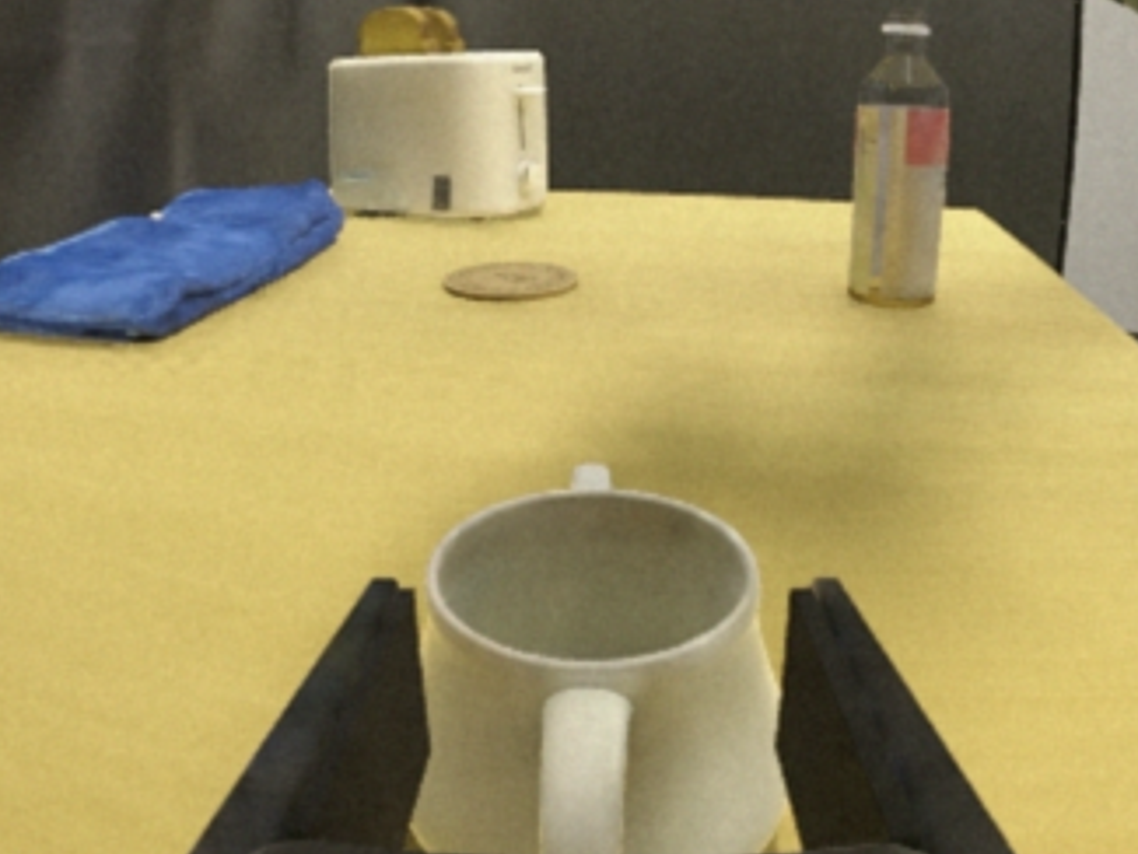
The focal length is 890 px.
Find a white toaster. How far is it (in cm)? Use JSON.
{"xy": [498, 120], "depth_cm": 83.5}
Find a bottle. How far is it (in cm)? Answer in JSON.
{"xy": [898, 215], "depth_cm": 56.2}
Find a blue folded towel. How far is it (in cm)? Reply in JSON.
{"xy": [127, 302], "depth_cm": 49.7}
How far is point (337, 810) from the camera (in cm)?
7.5
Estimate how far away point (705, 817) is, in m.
0.141
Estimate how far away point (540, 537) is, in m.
0.192
